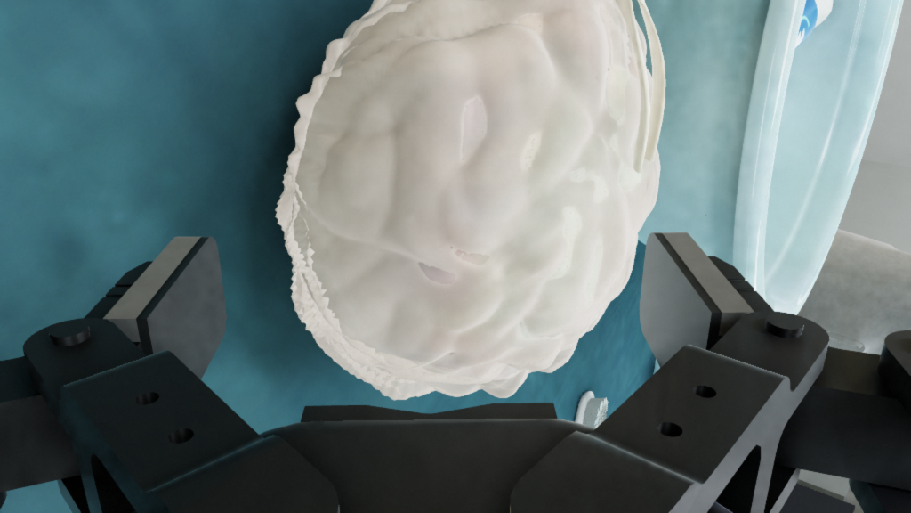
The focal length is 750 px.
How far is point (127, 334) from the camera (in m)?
0.113
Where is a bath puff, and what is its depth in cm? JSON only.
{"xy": [524, 229], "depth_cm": 16.0}
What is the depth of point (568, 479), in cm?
6.6
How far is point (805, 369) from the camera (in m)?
0.097
